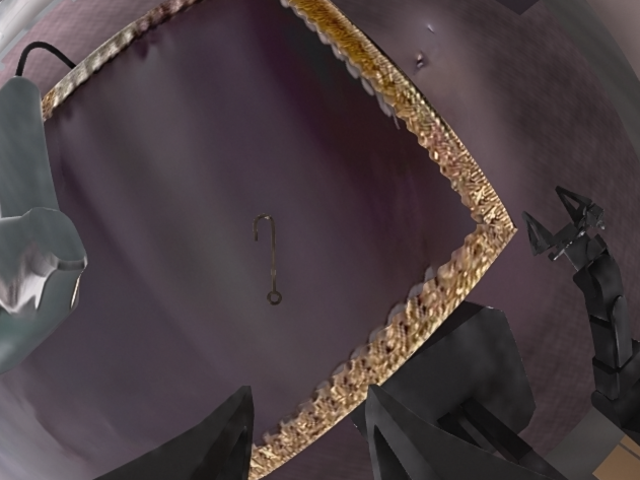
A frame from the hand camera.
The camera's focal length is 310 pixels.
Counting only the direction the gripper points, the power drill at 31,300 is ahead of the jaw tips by 21mm.
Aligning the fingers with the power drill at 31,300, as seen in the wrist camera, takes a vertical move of 22mm up.
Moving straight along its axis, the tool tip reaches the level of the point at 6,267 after 18mm.
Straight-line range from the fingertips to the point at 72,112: 240mm.
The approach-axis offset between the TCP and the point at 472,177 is 94mm.
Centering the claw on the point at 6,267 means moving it 154mm left and 40mm up.
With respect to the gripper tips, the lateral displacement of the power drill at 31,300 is 141mm left.
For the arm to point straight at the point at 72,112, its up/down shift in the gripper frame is 128mm up.
